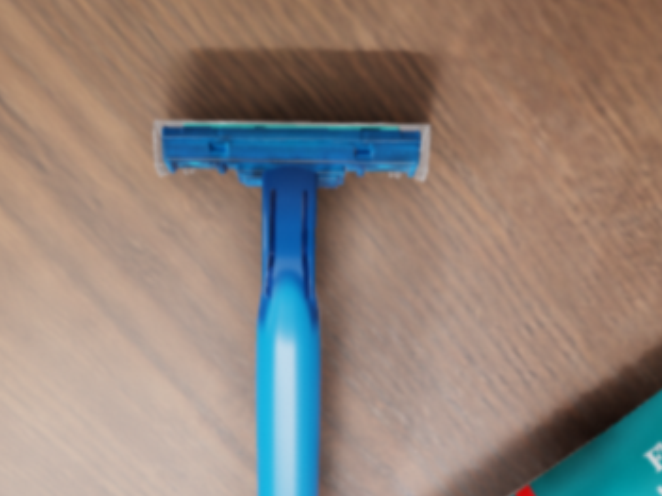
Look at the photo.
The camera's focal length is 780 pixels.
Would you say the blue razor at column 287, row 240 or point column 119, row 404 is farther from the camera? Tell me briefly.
Probably point column 119, row 404.
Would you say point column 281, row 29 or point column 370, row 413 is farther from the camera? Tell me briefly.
Probably point column 370, row 413.
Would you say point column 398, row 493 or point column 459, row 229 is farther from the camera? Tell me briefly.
Probably point column 398, row 493.
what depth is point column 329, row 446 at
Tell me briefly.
Roughly 15.7 centimeters.
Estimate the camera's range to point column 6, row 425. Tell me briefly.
Its depth is about 15.4 centimeters.
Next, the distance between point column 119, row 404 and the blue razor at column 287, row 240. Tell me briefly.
Approximately 5.8 centimeters.
